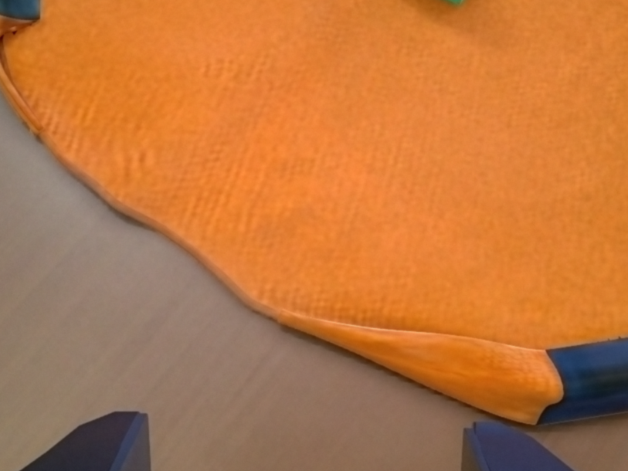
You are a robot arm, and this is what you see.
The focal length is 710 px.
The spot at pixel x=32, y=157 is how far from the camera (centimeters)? 21.1 cm
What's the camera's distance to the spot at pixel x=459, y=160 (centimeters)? 21.6 cm
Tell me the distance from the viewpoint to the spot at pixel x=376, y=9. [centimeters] 22.9 cm
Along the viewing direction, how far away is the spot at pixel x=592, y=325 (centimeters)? 20.3 cm
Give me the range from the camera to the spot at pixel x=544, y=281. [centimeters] 20.6 cm
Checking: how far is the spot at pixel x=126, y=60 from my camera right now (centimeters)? 21.9 cm
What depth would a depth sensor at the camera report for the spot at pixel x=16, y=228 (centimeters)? 20.4 cm
